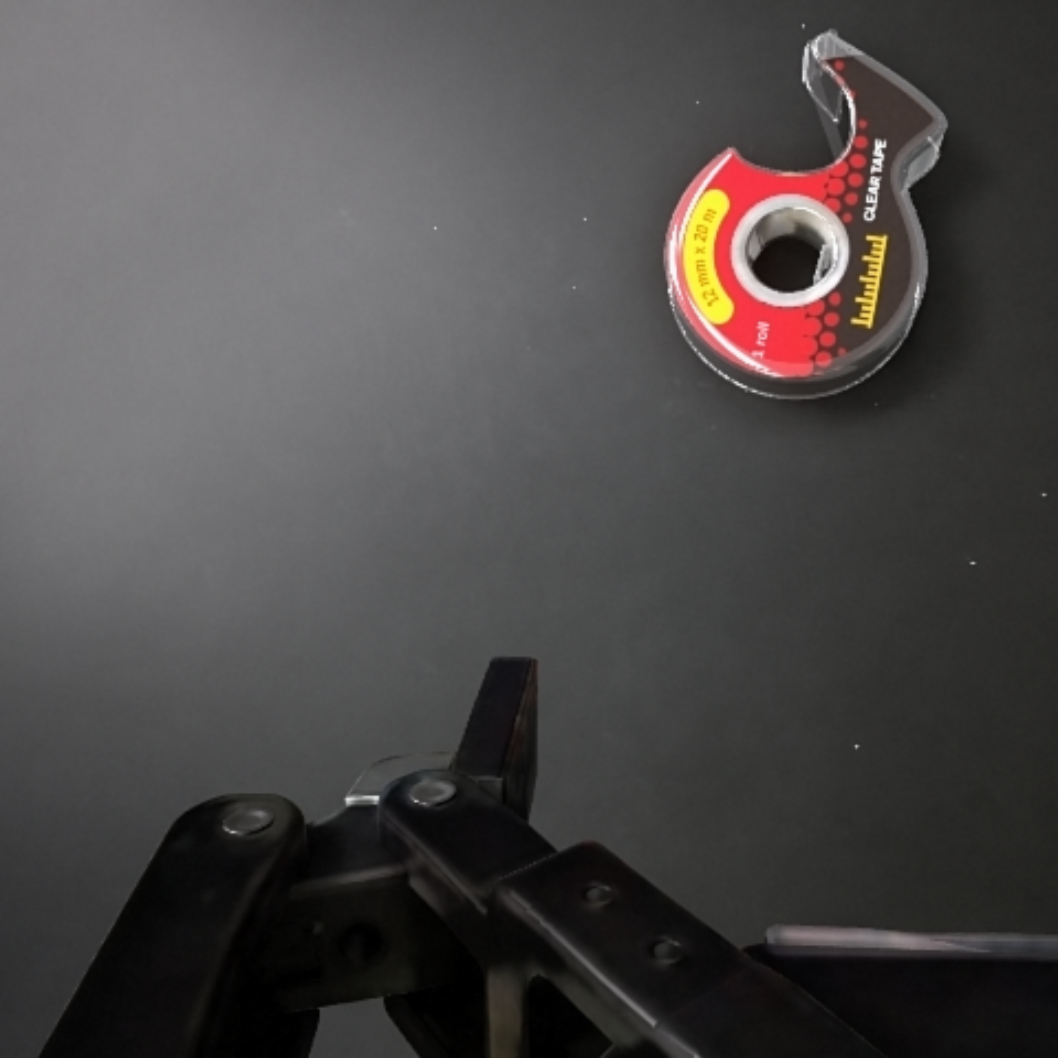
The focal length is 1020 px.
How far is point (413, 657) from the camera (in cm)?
27.8
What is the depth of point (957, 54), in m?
0.28
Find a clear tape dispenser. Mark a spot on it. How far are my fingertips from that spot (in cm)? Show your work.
Where the fingertips would meet: at (800, 689), depth ≈ 17.0 cm
Clear tape dispenser: at (836, 329), depth ≈ 26.0 cm
Forward = object depth - fingertip depth = 26.0 - 17.0 = 9.0 cm
Right of the fingertips ≈ 2.6 cm
Down from the fingertips ≈ -7.8 cm
Distance = sqrt(forward^2 + right^2 + down^2) = sqrt(9.0^2 + 2.6^2 + (-7.8)^2) = 12.2 cm
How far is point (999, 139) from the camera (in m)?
0.28
